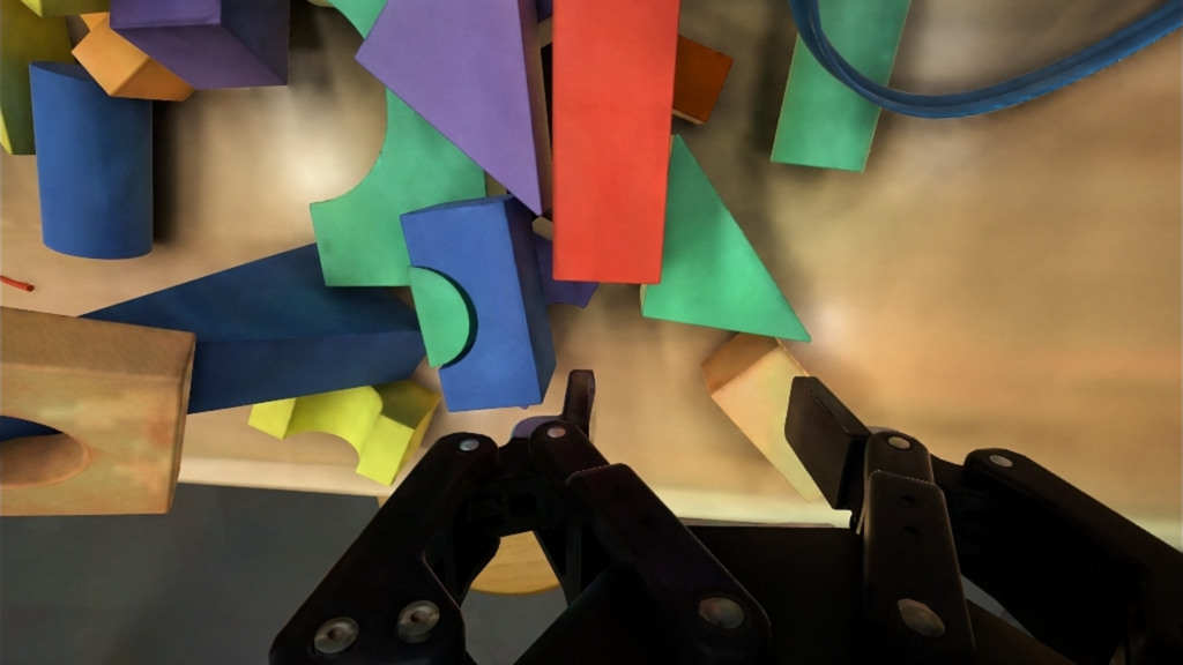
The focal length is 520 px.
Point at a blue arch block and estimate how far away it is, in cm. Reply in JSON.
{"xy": [499, 365], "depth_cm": 19.1}
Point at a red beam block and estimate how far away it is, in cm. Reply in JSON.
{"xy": [595, 101], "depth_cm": 16.1}
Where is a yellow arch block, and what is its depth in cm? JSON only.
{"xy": [391, 418], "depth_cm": 24.7}
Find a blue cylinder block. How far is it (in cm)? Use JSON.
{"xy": [117, 195], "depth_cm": 23.0}
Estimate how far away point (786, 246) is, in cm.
24.5
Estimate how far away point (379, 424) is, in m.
0.248
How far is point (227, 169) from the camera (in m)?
0.250
